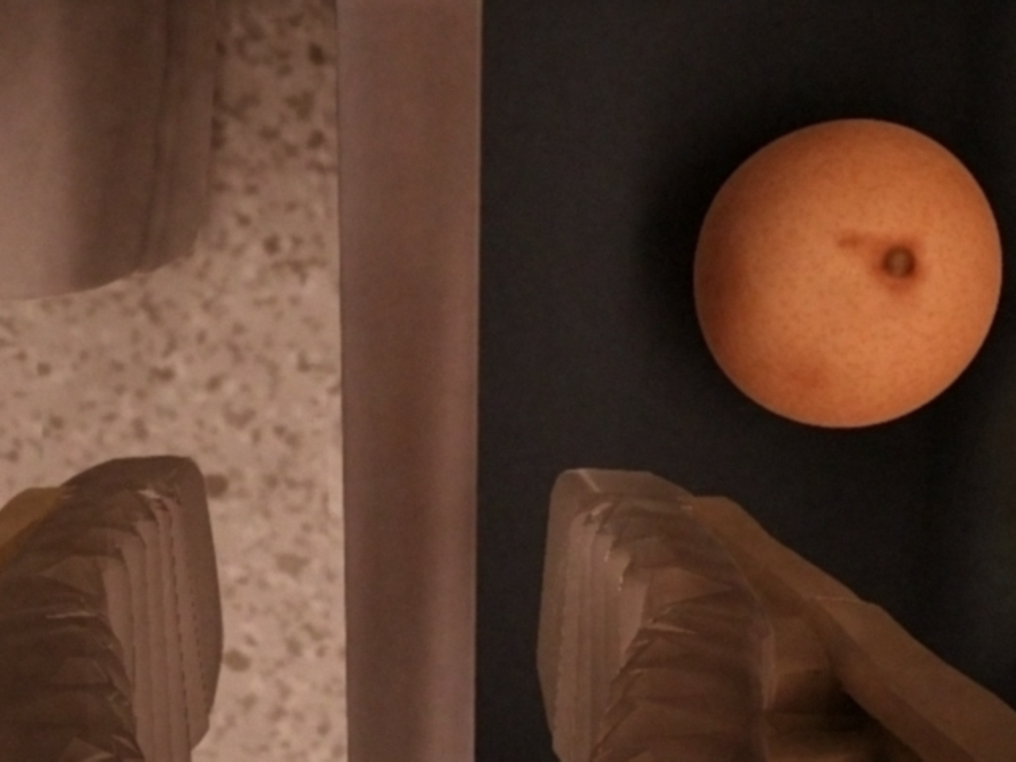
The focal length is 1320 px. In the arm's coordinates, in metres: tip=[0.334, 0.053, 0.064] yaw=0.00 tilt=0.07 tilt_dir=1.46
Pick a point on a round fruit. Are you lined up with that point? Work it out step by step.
Round fruit: at (865, 223)
Spot straight below the gripper: (399, 473)
Gap right in the picture ≈ 0.080 m
Gap up in the picture ≈ 0.024 m
Picture right, in the arm's axes = (cos(yaw), sin(yaw)) = (cos(0.00), sin(0.00)) = (1.000, 0.000)
Picture up, in the arm's axes = (-sin(yaw), cos(yaw)) = (0.000, 1.000)
Move = gap right × picture right + gap up × picture up = 0.080 × (1.000, 0.000) + 0.024 × (0.000, 1.000) = (0.080, 0.024) m
Target = tip + move = (0.334, 0.053) + (0.080, 0.024) = (0.414, 0.077) m
Distance to move = √(0.080² + 0.024²) = 0.084 m
Lined up (within 0.02 m)? 0.084 ≥ 0.02, so no
